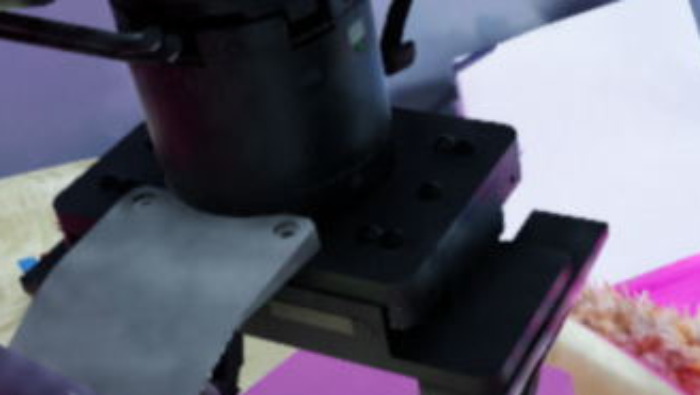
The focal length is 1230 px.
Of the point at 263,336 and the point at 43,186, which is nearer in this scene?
the point at 263,336

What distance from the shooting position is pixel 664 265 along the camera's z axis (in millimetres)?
776

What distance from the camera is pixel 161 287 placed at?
0.271 metres

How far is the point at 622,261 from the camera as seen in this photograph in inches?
29.91

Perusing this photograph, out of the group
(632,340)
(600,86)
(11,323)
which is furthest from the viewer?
(600,86)

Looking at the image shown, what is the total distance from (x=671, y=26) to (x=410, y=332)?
1.805ft

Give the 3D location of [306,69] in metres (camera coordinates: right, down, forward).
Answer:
(-0.009, -0.027, 0.263)

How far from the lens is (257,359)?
1.491 ft

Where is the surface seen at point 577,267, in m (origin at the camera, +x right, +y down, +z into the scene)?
(0.055, 0.017, 0.297)

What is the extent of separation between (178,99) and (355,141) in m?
0.041

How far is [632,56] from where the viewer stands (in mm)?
760

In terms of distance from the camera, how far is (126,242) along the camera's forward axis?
284mm

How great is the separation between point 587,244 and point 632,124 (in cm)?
47.7

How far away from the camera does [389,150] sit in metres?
0.293

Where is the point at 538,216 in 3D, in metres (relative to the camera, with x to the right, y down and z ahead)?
(0.049, 0.005, 0.316)

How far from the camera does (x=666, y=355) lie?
58.8 centimetres

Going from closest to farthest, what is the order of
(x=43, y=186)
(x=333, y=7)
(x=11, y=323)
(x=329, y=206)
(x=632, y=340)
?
(x=333, y=7) → (x=329, y=206) → (x=11, y=323) → (x=43, y=186) → (x=632, y=340)

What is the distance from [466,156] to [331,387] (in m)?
0.117

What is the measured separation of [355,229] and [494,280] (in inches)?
1.41

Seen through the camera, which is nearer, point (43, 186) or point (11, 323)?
point (11, 323)

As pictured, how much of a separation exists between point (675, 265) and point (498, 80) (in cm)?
17.8

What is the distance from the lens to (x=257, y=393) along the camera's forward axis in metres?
0.381

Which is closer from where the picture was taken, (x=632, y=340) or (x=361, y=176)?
(x=361, y=176)
